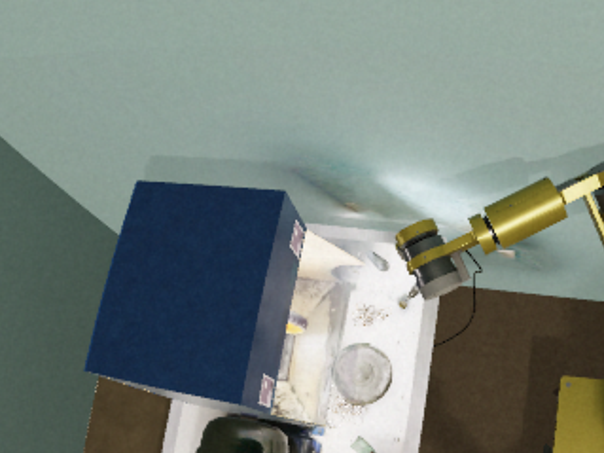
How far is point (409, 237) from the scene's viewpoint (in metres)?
0.80

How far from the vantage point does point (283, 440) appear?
0.99 metres

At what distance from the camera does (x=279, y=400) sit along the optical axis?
3.950 feet

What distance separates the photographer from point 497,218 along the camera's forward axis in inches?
29.52

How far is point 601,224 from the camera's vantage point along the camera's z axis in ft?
2.40

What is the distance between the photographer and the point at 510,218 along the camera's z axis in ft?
2.44

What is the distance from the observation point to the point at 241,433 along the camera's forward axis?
0.95m

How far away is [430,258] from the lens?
2.543 feet

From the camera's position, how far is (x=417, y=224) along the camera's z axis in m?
0.80
